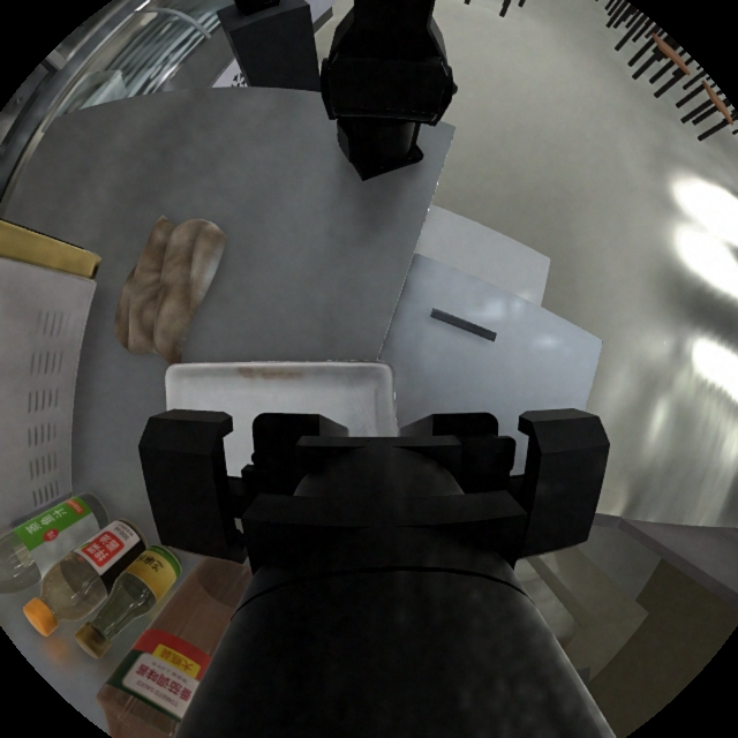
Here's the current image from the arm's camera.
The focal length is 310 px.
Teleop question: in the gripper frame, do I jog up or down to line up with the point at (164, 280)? Up
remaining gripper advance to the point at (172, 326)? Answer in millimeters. ~53 mm
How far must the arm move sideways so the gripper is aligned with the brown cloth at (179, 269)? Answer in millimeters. Left 176 mm
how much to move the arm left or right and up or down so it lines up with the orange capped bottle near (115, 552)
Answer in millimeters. Left 271 mm; down 153 mm
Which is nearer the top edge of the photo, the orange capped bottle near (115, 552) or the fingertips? The fingertips
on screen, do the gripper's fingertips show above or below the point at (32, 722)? Above
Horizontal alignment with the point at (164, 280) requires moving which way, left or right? Left
